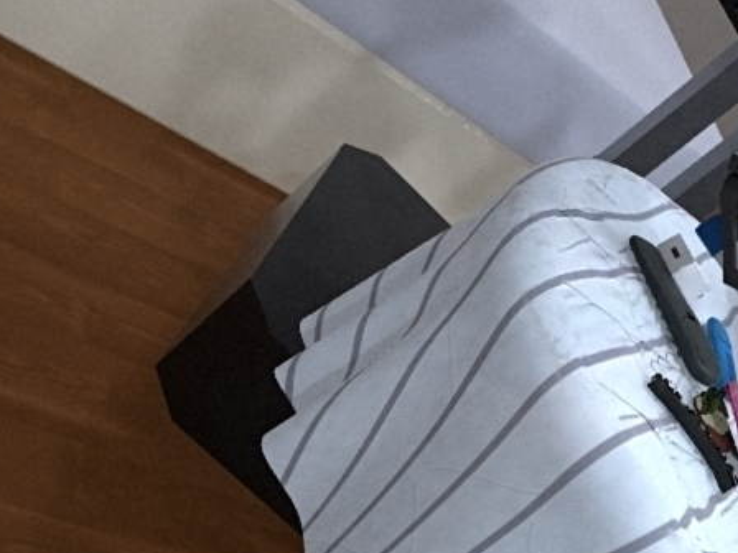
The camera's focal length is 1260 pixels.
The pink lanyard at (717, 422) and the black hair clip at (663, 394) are 7.8 centimeters apart.
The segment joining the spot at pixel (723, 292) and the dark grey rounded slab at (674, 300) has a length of 19.4 centimeters.
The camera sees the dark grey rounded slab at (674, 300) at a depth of 105.6 centimeters.
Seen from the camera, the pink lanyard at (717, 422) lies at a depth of 99.0 centimeters.
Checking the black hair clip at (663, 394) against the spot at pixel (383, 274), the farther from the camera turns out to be the spot at pixel (383, 274).
